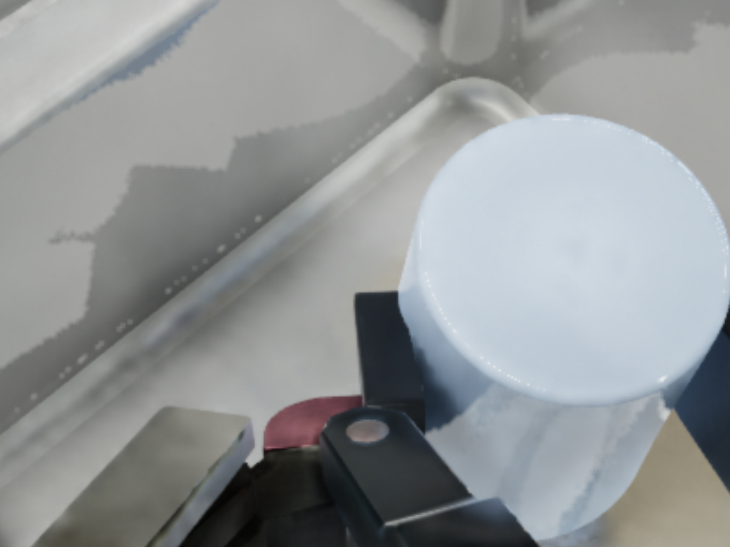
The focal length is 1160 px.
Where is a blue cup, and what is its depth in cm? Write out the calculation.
Location: (560, 343)
Edge pixels: (412, 233), (683, 391)
Size in the image = √((683 - 412)² + (391 - 233)²) = 314 px
Real size ≈ 3.7 cm
Distance = focal length × real size / size in the image = 1160 × 3.7 / 314 = 13.7 cm
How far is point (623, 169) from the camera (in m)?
0.142
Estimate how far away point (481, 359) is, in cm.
13.2
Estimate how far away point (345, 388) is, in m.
0.221
